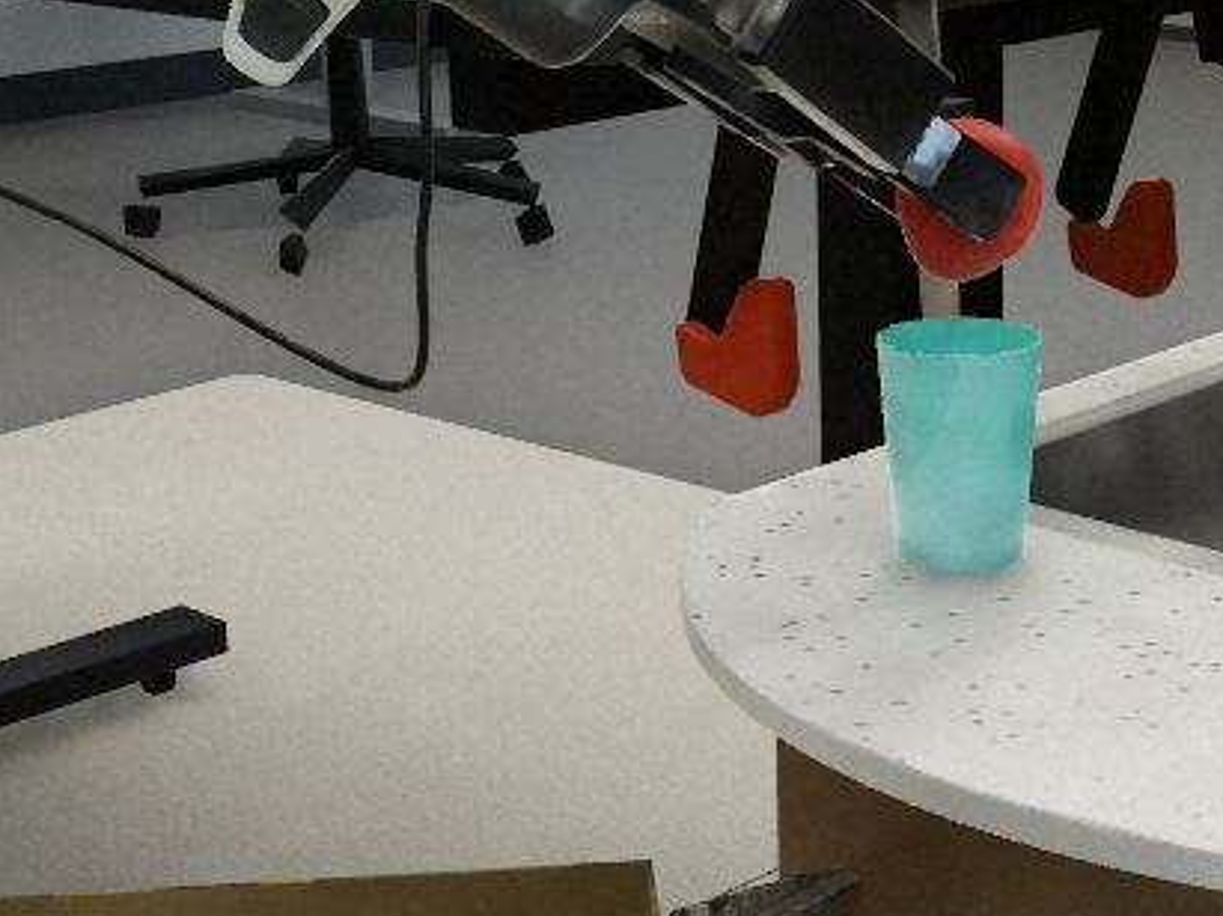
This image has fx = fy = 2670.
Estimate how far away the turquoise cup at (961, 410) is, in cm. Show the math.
Real size: about 7.8 cm
Edges: (961, 318), (961, 573)
Apparent size = 573 - 318 = 255 px
Depth = focal length * real size / apparent size = 2670 * 7.8 / 255 = 81.7 cm
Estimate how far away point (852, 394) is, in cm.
120.9
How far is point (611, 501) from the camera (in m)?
2.669
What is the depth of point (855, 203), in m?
1.185
